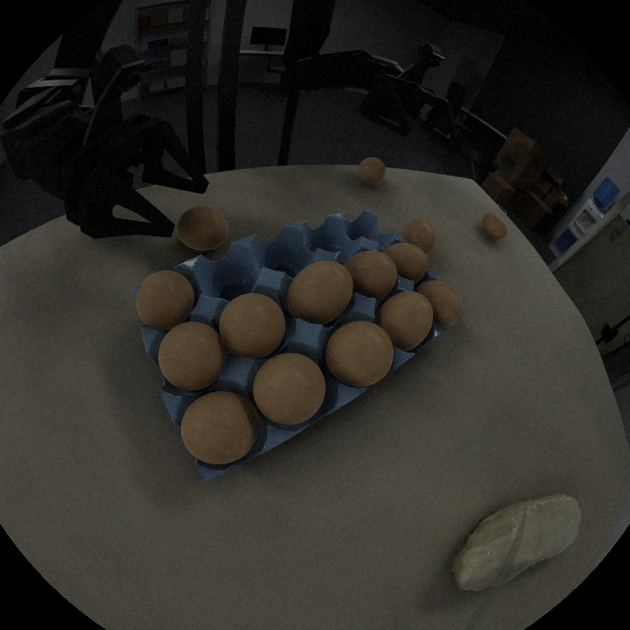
Tell me how far it is between the brown egg located at (203, 221) and pixel (74, 266). Round it. Reply in plain English.
Answer: Around 6 inches, point to point.
Distance of the brown egg located at (203, 221) from the lens? Round it. Reply in plain English.
Answer: The brown egg located at (203, 221) sits about 8 inches away.
Which would the camera see as farther away: pixel (431, 514) or pixel (74, 266)? Reply in plain English.
Answer: Pixel (74, 266), I'd say.
What's the depth of pixel (93, 217) in this frame? Round it. Reply in plain English.
Answer: It's roughly 6 inches from the lens.
Pixel (308, 341) — depth? Round it. Reply in plain English.
Answer: The camera is 6 inches from pixel (308, 341).
Tell which is farther away: pixel (213, 283) or pixel (116, 458). Reply in plain English.
Answer: Pixel (213, 283) is farther.
Quick check: how far is pixel (213, 283) from pixel (116, 458)? Round it. Reply in plain English.
Answer: My estimate is 6 inches.
